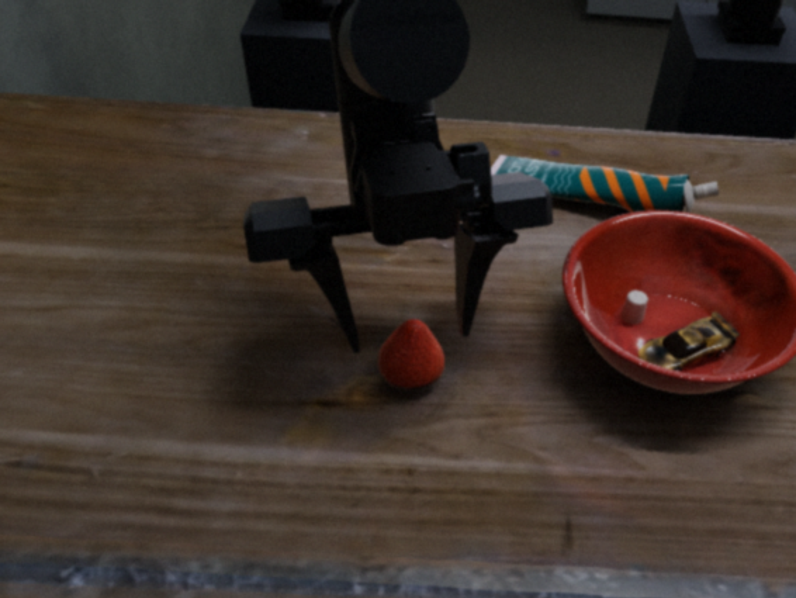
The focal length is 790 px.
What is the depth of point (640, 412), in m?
0.527
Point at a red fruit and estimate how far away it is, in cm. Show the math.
Location: (414, 362)
Edges: (388, 383), (434, 337)
Apparent size = √((434 - 388)² + (383 - 337)²) = 65 px
Physical size ≈ 4.4 cm
Distance from the camera = focal length × physical size / apparent size = 790 × 4.4 / 65 = 53.5 cm
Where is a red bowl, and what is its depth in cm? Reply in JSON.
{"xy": [630, 249], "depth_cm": 58.8}
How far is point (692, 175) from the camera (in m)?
0.712
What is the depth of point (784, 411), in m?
0.532
